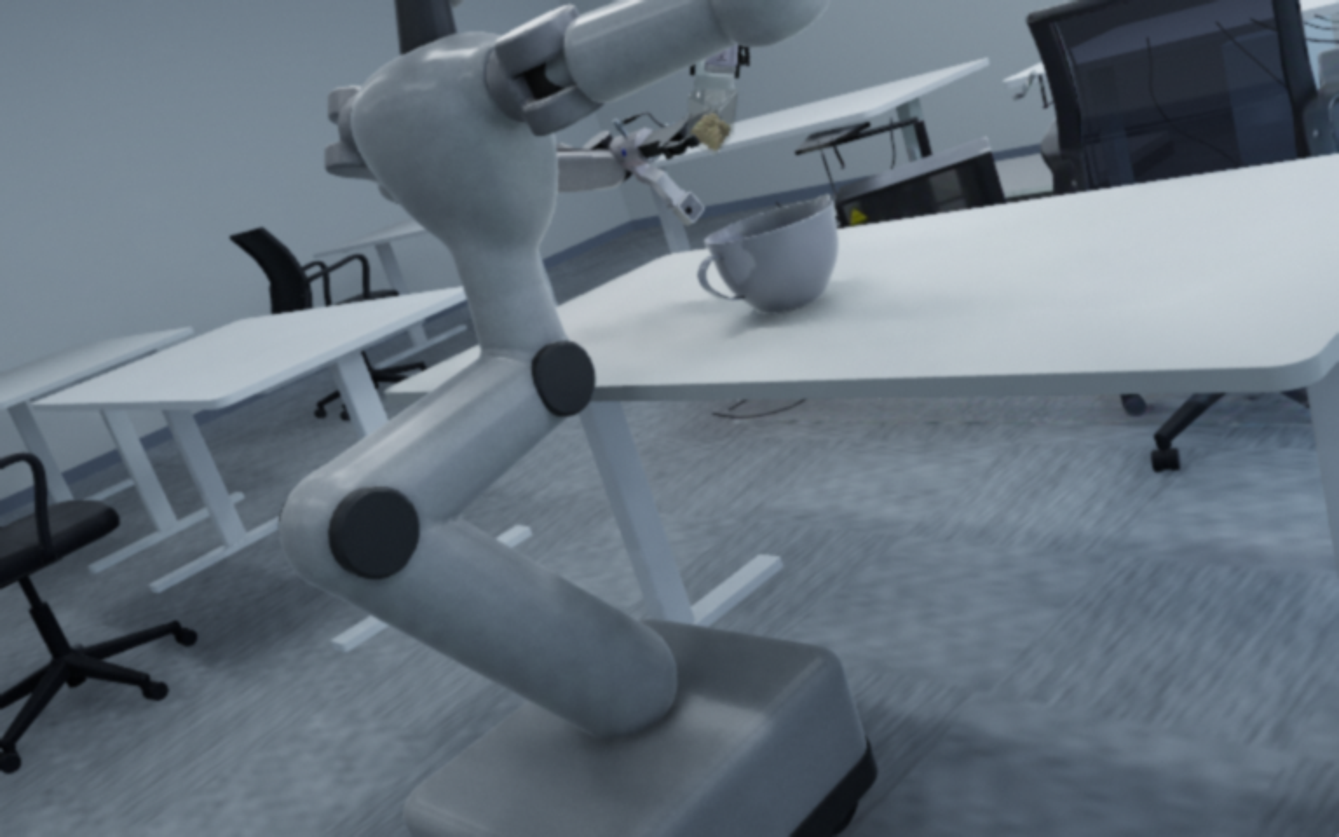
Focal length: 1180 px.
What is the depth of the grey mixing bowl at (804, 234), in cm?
178.6
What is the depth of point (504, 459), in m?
1.555
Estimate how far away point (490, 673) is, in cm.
158.7
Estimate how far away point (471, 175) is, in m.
1.477
